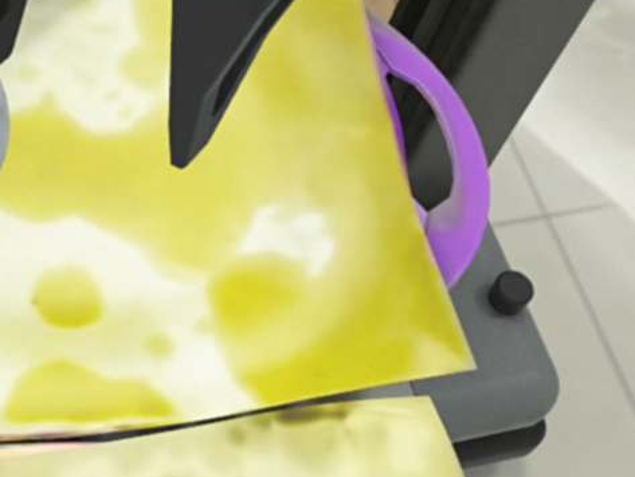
<question>In the actual world, the surface at (290, 198) is how far from the purple tray near (461, 230), in centimetres?</question>
<answer>8.9 cm</answer>
<question>Of the purple tray near (461, 230) and the surface at (431, 128), which one is farther from the camera?</question>
<answer>The surface at (431, 128)</answer>
<question>Work out how far the surface at (524, 101) is from the surface at (475, 226). (in centimetres)</question>
<answer>57.3 cm</answer>
<question>Please compare the surface at (290, 198) and the surface at (524, 101) and say which is nearer to the camera.</question>
<answer>The surface at (290, 198)</answer>
